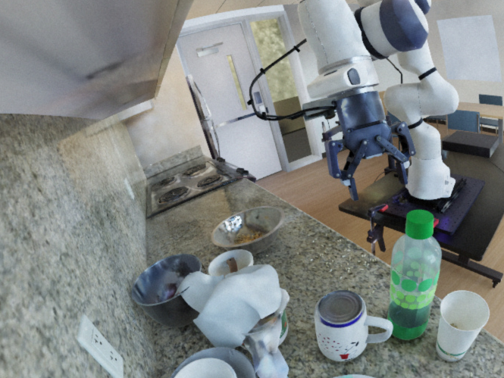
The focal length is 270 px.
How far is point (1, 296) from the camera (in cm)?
17.9
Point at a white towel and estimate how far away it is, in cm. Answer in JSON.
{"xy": [227, 310], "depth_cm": 45.6}
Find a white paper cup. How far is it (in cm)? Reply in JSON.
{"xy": [449, 338], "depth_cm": 33.5}
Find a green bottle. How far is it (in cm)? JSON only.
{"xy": [418, 270], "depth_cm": 34.6}
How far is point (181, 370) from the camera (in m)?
0.443
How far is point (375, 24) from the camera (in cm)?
31.6
